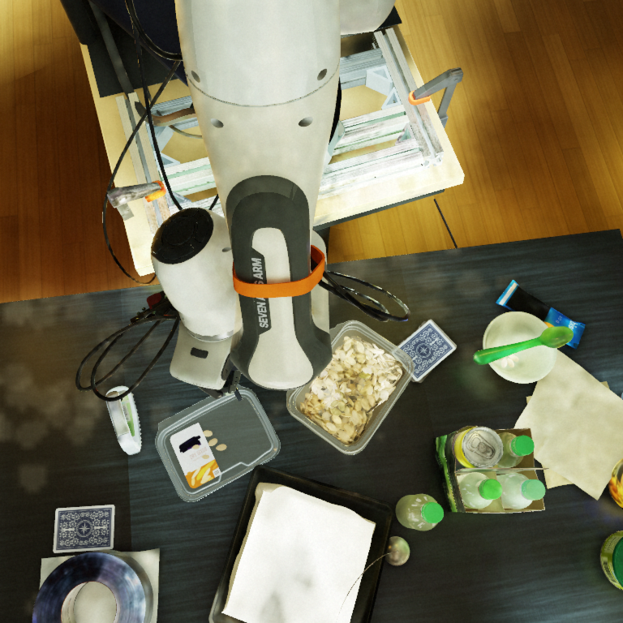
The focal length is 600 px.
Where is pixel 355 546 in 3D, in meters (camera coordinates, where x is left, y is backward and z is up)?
(-0.060, -0.820, -0.321)

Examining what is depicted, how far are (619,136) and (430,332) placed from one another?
1.444 meters

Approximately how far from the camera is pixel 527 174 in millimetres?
1946

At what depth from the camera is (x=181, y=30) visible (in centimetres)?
38.2

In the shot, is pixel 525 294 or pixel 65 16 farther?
pixel 65 16

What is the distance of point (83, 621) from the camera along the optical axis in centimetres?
85.9

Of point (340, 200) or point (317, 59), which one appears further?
point (340, 200)

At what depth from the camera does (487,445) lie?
0.803 meters

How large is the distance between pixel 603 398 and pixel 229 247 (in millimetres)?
697

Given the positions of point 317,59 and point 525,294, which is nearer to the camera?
point 317,59

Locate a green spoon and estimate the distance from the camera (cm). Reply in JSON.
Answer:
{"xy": [549, 336], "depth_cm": 93.3}

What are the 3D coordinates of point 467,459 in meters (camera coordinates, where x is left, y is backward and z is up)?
(-0.207, -0.795, -0.196)

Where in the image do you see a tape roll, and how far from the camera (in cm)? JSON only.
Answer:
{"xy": [58, 601], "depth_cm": 82.4}

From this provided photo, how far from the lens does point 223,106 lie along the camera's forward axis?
1.318 ft

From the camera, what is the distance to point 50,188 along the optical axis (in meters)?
1.897

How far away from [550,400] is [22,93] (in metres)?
1.912

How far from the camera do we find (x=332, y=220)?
1.044 m

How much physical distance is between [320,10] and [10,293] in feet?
5.544

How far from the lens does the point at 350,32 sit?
0.688 m

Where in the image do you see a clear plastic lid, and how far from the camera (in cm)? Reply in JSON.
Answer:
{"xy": [175, 440], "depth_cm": 93.6}
